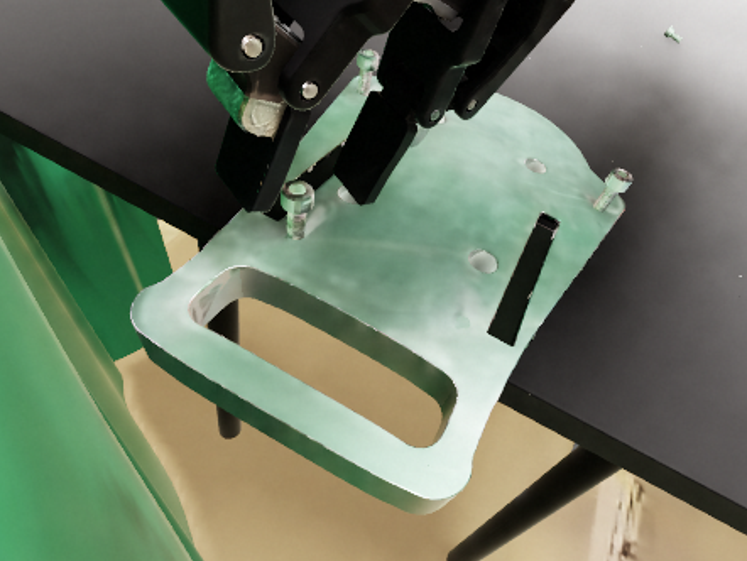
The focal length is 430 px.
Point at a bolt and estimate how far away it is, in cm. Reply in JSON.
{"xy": [296, 191], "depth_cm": 16.9}
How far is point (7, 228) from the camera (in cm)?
37.5
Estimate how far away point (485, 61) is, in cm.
16.2
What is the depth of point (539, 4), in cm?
14.1
